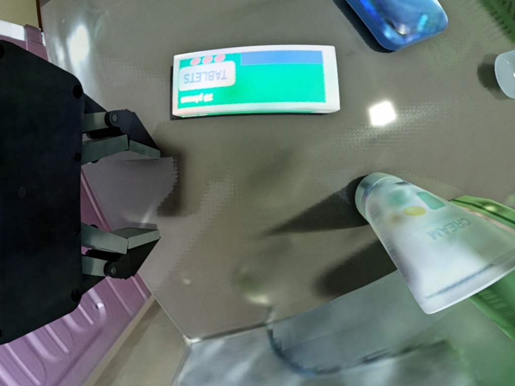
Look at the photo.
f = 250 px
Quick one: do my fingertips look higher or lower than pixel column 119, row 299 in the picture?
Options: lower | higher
higher
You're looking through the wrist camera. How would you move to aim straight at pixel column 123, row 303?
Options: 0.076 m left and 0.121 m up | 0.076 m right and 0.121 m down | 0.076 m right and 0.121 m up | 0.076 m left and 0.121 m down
0.076 m left and 0.121 m down
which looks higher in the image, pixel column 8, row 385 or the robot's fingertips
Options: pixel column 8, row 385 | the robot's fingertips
the robot's fingertips
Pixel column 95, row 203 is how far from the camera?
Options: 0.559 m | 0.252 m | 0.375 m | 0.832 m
0.252 m
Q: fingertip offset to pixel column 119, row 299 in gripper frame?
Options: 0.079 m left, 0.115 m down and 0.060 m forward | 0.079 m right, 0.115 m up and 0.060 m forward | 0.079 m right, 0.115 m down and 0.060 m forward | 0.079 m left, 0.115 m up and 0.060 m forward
0.079 m left, 0.115 m down and 0.060 m forward
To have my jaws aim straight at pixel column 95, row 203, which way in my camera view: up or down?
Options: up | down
down
